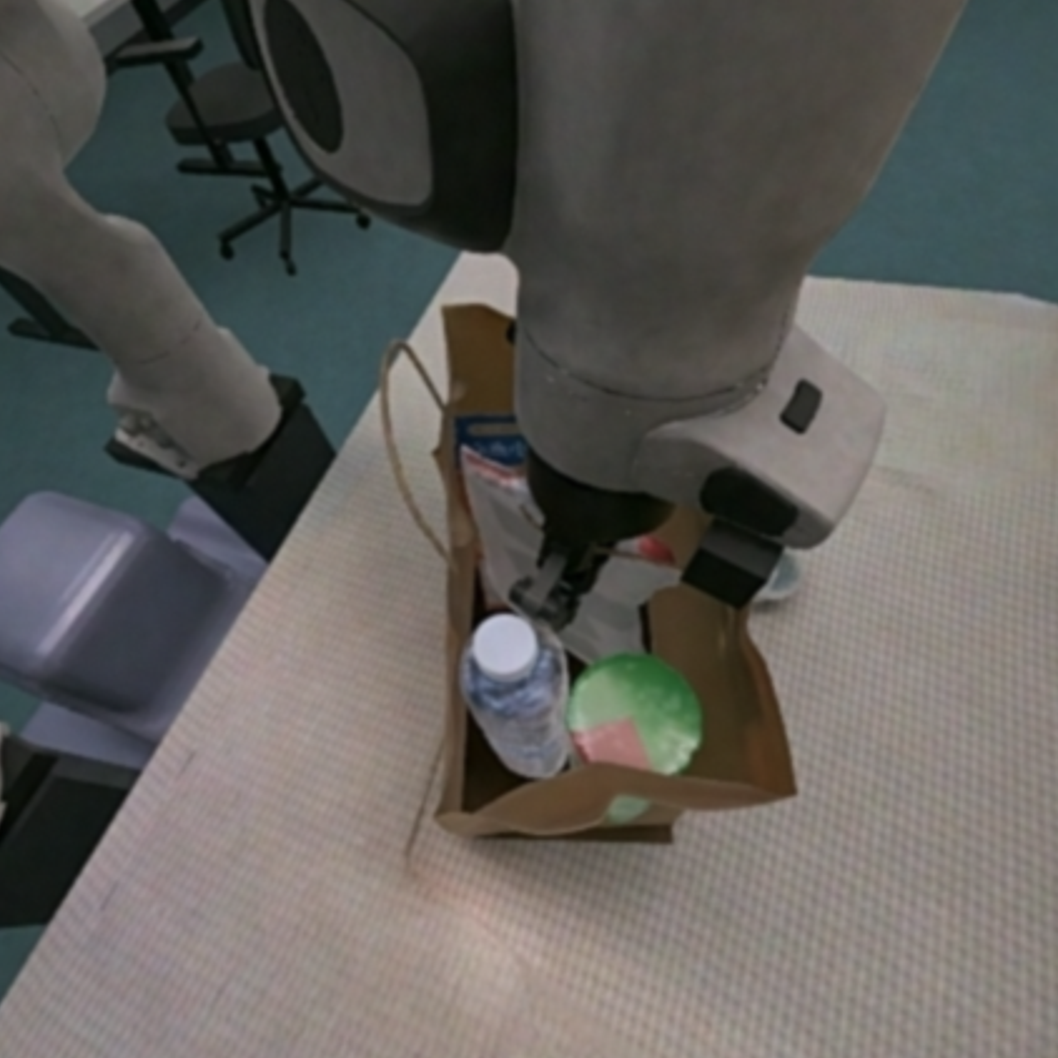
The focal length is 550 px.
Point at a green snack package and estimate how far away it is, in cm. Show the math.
Pixel: (610, 700)
Opposite edges: (566, 708), (701, 716)
Size in pixels = sqrt((701 - 566)^2 + (716 - 708)^2) = 135 px
True size: about 6.6 cm
Distance = focal length * true size / size in pixels = 550 * 6.6 / 135 = 26.9 cm
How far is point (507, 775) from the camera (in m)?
0.472
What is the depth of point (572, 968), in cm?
40.2
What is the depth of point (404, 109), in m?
0.128
